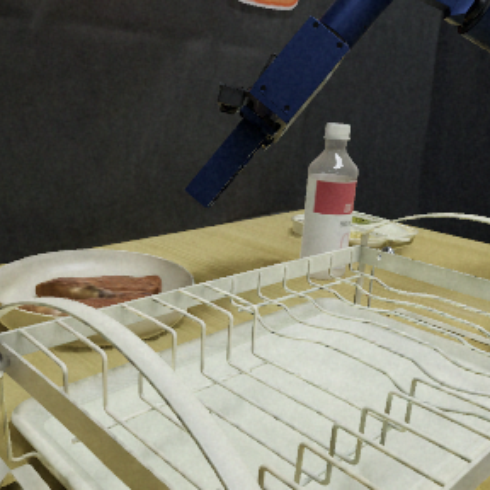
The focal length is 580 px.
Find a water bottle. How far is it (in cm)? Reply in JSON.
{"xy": [332, 210], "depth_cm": 72.4}
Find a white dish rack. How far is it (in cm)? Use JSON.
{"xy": [126, 463], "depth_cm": 25.7}
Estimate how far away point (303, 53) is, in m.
0.50
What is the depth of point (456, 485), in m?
0.25
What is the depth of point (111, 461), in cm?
26.8
